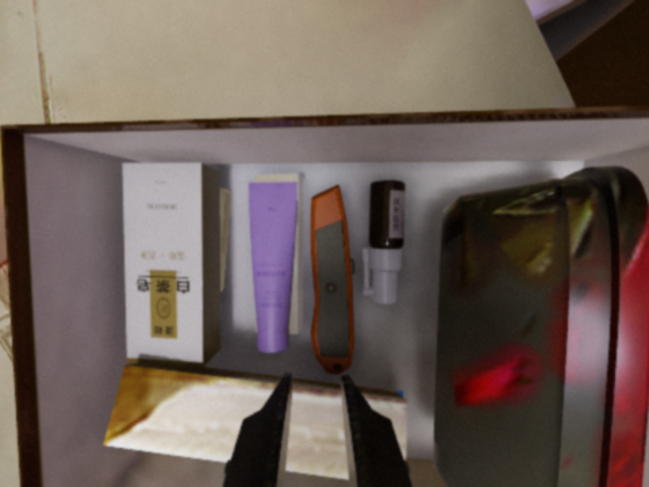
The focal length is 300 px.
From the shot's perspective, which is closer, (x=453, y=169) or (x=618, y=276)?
(x=618, y=276)

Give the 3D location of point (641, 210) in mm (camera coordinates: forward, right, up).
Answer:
(130, 130, 14)

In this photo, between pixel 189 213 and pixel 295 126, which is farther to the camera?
pixel 189 213

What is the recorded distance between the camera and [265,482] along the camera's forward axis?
0.08 meters

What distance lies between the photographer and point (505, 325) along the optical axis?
0.506 ft

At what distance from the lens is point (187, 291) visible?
0.20 metres

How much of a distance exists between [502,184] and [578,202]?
93 millimetres

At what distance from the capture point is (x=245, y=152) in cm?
19.9

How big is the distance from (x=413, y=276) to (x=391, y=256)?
3.6cm

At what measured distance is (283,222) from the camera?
0.22 meters

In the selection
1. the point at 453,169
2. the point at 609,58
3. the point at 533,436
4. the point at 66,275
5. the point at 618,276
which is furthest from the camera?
the point at 609,58

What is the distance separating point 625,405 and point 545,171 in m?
0.16

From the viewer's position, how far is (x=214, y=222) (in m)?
0.22

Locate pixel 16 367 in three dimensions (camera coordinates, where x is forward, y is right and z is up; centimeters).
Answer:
(15.1, -15.8, -6.3)

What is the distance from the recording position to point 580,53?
2.429 feet

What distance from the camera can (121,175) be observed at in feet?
0.71

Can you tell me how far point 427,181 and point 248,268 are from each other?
15.9 centimetres
